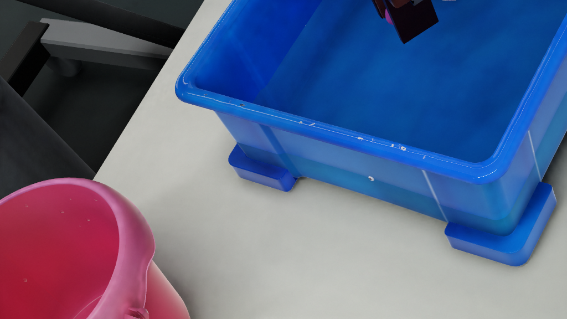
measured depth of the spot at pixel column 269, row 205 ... 62.2 centimetres
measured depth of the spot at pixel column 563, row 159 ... 56.6 centimetres
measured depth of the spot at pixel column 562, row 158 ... 56.6 centimetres
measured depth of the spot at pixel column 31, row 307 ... 60.3 centimetres
